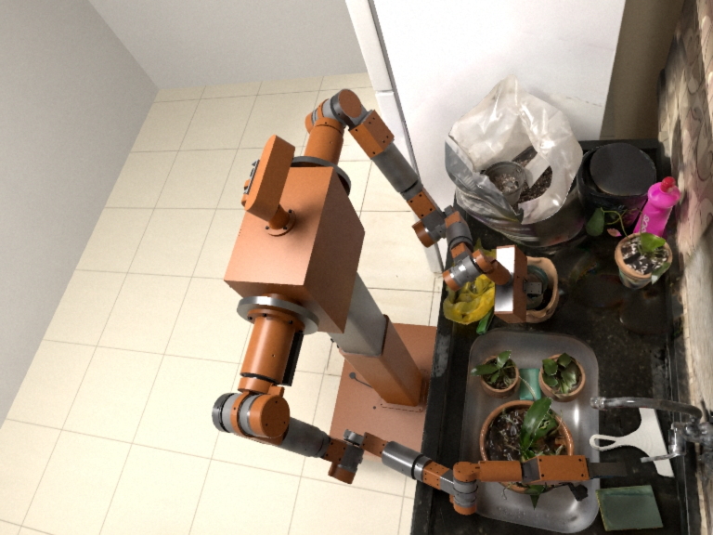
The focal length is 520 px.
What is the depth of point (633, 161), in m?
1.31
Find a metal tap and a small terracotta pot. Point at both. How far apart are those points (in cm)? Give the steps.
Metal tap: at (694, 425), depth ≈ 95.8 cm
Small terracotta pot: at (493, 382), depth ≈ 134.5 cm
Gap in the image plane ≈ 27.1 cm
Depth gap = 134.5 - 95.8 = 38.7 cm
Distance = √(gap in the image plane² + depth gap²) = √(27.1² + 38.7²) = 47.2 cm
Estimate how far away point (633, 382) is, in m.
1.25
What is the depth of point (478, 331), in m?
1.39
